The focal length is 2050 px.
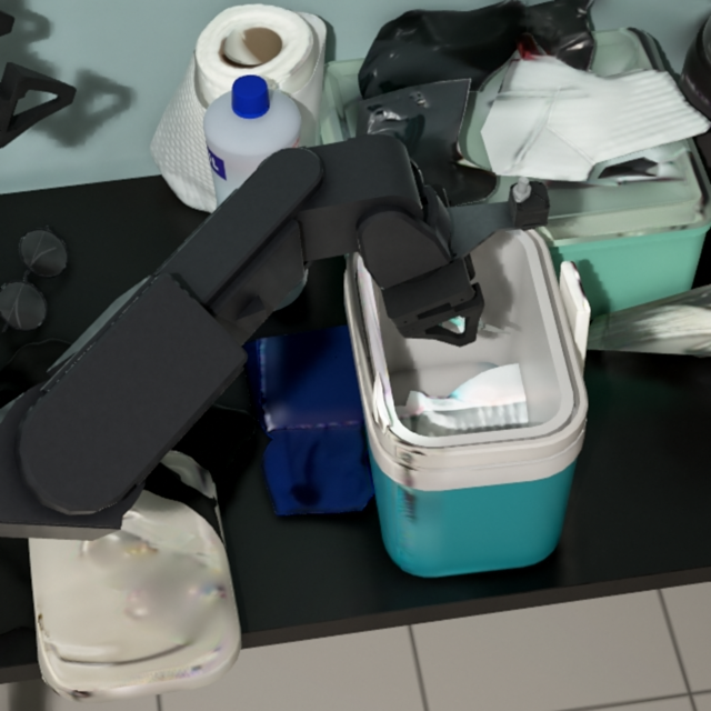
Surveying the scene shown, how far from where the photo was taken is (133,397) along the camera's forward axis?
4.257 feet

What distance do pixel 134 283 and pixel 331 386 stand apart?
22.9 cm

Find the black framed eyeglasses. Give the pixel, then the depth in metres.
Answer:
[49,259], 1.912 metres

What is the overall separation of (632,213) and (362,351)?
0.993 feet

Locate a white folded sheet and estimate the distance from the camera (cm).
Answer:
[588,114], 183.4 cm

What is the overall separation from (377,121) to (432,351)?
0.21 metres

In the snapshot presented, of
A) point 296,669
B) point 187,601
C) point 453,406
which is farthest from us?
point 296,669

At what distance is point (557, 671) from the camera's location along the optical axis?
2.44 m

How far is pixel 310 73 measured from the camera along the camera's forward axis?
1.84 m

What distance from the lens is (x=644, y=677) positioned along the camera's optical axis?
2437mm

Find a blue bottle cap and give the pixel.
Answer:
(256, 92)

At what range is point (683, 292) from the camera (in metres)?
1.85

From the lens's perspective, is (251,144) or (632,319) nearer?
(251,144)

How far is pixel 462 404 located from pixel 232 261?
437mm

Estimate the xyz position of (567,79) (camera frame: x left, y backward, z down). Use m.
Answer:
(-0.193, -1.867, -0.252)

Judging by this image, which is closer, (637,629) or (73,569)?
(73,569)

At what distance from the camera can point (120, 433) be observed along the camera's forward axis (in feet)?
4.23

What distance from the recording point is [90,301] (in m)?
1.90

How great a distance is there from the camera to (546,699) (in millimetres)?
2419

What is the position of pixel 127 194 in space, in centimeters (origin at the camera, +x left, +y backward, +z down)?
(22.2, -198.9, -15.6)

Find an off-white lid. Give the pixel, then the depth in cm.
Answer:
[173, 621], 161.3 cm
